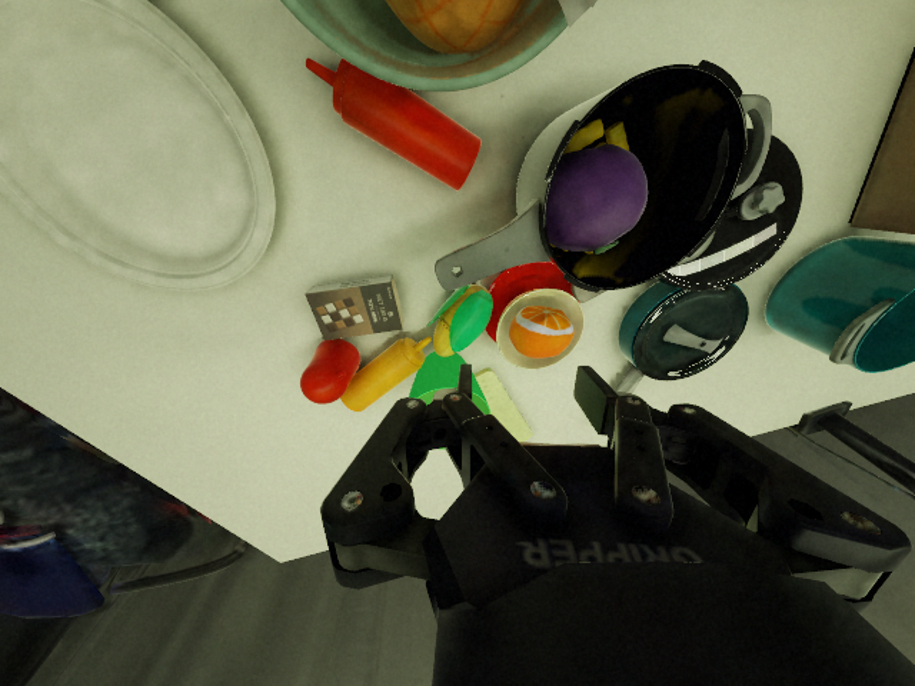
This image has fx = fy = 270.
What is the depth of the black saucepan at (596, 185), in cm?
17.9
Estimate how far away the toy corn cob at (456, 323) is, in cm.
25.6
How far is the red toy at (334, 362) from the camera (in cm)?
25.0
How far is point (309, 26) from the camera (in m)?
0.110
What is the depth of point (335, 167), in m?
0.207
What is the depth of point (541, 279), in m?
0.264
